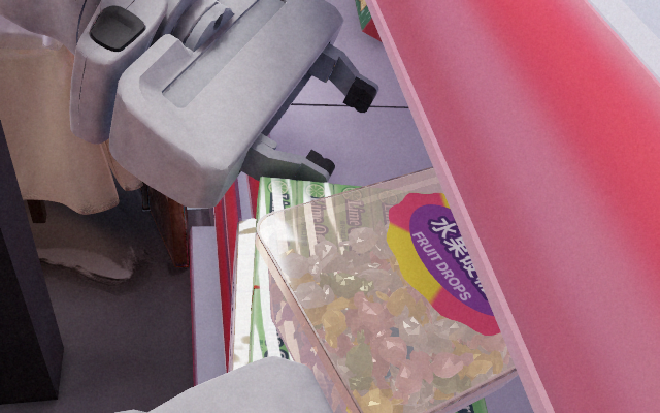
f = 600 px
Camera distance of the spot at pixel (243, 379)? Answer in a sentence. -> The distance between the lens and the spot at pixel (243, 379) is 18.9 centimetres.
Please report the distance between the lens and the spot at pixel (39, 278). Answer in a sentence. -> Judging by eye, the spot at pixel (39, 278) is 128.5 centimetres from the camera.
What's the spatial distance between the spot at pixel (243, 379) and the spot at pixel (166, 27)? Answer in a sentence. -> distance from the spot at pixel (243, 379) to the spot at pixel (166, 27) is roughly 22.4 centimetres
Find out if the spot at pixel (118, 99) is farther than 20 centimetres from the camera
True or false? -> True.
